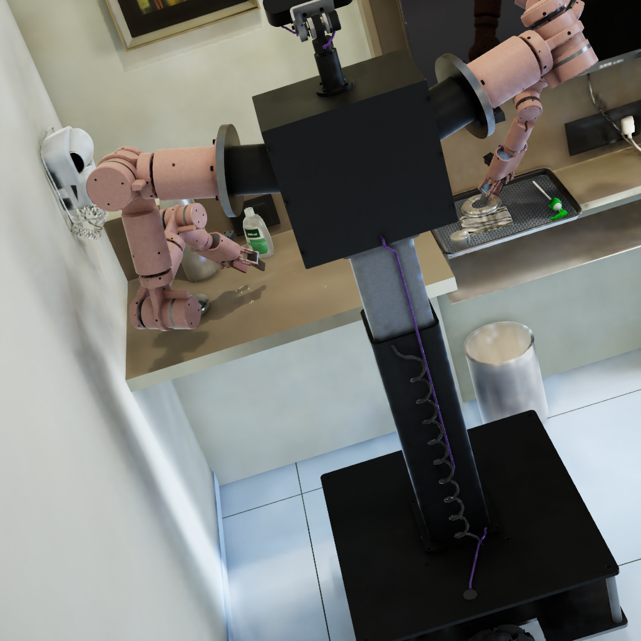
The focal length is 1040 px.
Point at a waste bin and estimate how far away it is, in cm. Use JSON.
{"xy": [493, 367], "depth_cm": 289.7}
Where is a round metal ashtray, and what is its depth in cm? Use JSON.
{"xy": [476, 213], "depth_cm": 259.6}
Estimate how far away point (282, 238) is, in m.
2.756
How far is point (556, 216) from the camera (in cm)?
257.9
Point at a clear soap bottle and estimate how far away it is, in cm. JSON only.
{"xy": [258, 243], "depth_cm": 266.5}
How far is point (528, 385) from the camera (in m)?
2.944
